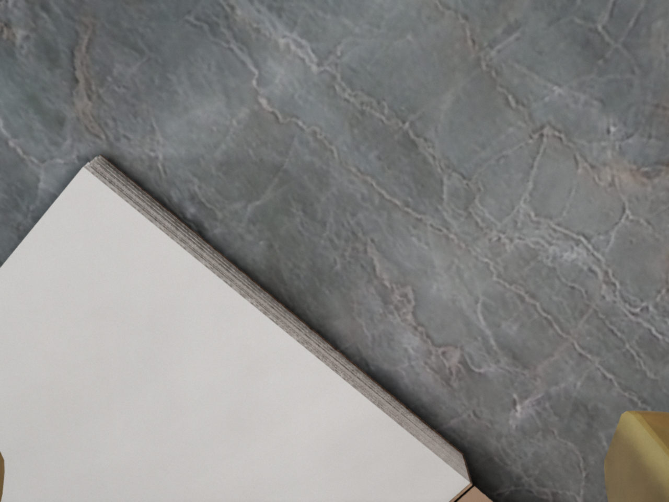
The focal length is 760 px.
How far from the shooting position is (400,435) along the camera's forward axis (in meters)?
0.214

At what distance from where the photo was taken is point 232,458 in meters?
0.216

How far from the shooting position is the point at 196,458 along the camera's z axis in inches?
8.51

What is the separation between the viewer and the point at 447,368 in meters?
0.224

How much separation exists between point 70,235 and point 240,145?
49mm

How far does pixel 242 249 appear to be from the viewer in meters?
0.212

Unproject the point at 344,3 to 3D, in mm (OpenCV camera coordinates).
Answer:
(3, -62, 192)

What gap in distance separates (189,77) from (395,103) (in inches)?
2.12

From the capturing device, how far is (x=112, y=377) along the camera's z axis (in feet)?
0.682

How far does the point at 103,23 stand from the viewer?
193 mm

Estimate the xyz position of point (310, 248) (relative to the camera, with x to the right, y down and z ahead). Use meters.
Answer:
(-0.007, -0.001, 0.212)

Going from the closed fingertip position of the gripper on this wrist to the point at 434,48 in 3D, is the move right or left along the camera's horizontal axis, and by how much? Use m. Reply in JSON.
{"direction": "right", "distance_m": 0.028}

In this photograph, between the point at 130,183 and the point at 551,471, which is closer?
the point at 130,183

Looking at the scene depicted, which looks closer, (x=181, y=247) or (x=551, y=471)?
(x=181, y=247)

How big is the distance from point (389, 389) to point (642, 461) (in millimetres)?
141

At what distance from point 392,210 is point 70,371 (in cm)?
9.8

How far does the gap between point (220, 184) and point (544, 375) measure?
0.359ft

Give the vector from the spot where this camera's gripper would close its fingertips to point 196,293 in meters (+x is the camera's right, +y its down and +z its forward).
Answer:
(-0.033, -0.010, 0.099)

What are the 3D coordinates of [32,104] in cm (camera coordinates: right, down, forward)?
(-7.9, -3.8, 20.0)

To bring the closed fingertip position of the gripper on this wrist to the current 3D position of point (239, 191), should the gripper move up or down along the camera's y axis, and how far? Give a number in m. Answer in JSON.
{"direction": "up", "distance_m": 0.038}

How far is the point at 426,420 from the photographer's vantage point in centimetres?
23.0

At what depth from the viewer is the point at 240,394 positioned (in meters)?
0.210

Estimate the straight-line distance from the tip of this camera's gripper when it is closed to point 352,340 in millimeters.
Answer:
120

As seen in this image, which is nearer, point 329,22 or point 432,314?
point 329,22

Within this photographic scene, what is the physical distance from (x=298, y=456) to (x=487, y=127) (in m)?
0.105
